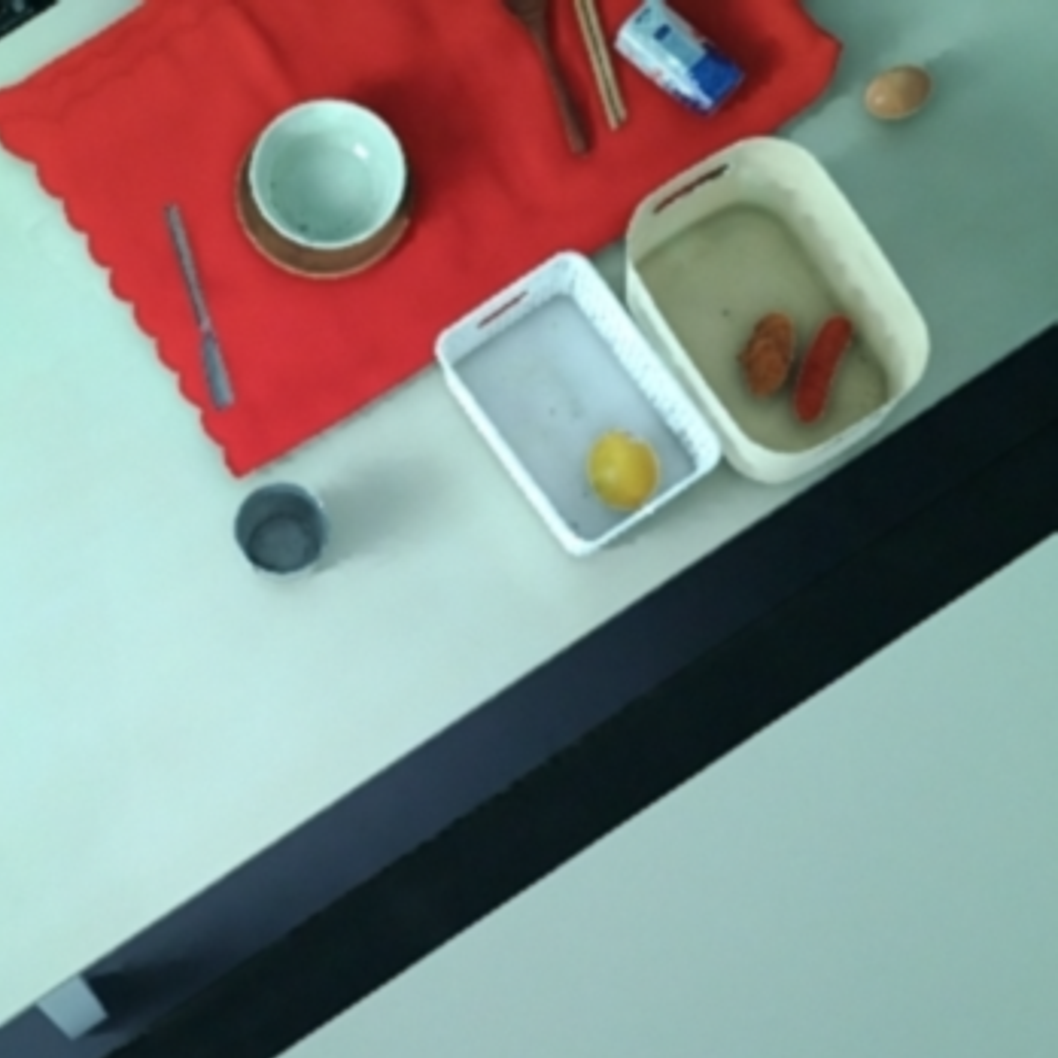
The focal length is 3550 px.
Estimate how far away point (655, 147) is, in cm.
299.0
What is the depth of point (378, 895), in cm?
363.8
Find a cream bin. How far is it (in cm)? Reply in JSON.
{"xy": [709, 266], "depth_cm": 298.4}
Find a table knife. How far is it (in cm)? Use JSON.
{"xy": [208, 351], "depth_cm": 297.1}
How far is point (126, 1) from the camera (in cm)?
304.0
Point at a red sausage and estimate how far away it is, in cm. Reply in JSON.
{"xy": [819, 387], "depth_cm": 293.7}
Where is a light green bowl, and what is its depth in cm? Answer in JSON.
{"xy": [305, 174], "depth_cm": 299.1}
